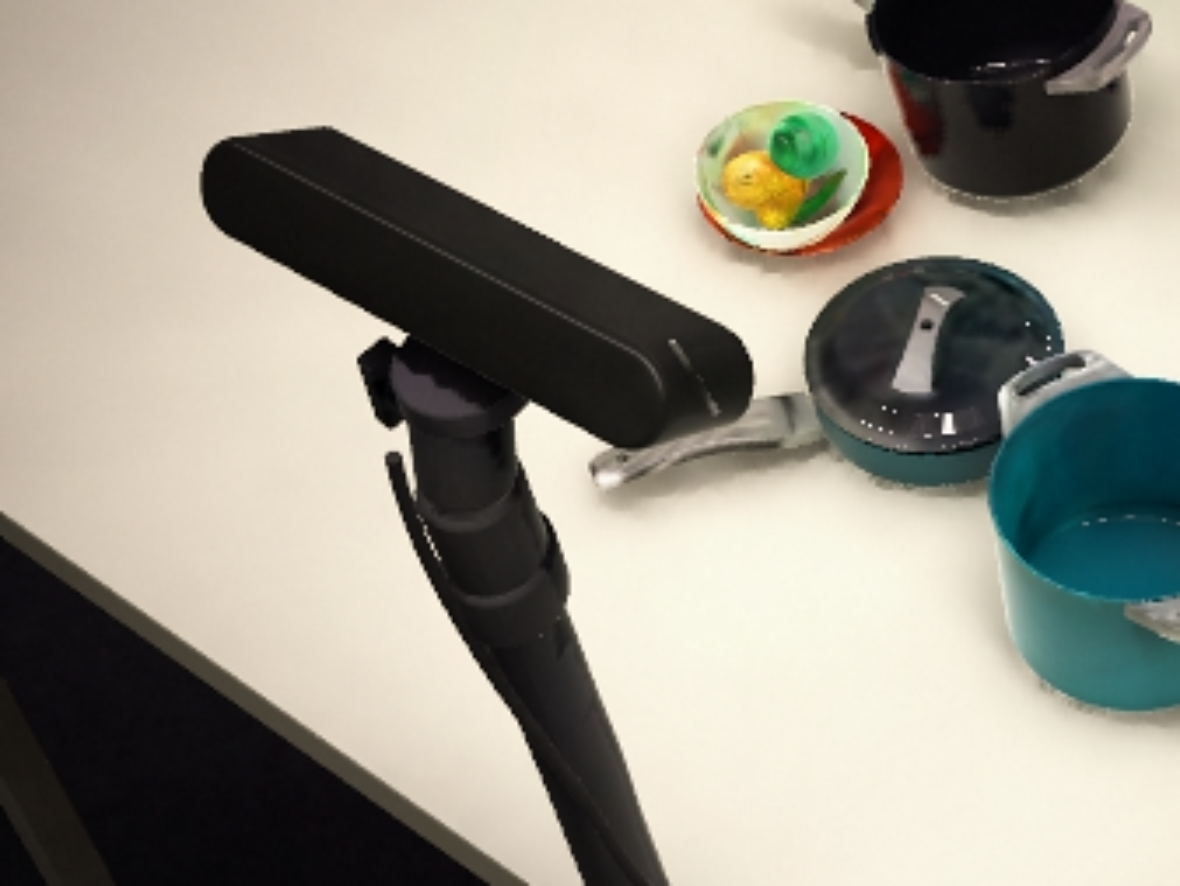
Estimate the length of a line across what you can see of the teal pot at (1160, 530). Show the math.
Actual span ≈ 13.4 cm
Edges: (1132, 374), (1132, 710)
Apparent span = 710 - 374 = 336 px
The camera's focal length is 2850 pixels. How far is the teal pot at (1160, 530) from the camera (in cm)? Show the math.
Distance from the camera = focal length * actual span / apparent span = 2850 * 13.4 / 336 = 113.7 cm
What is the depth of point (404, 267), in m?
0.755
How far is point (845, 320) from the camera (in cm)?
123.8
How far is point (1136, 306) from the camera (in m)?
1.281
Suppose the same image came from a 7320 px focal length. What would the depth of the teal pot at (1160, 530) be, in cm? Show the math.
Distance from the camera = focal length * actual span / apparent span = 7320 * 13.4 / 336 = 291.9 cm
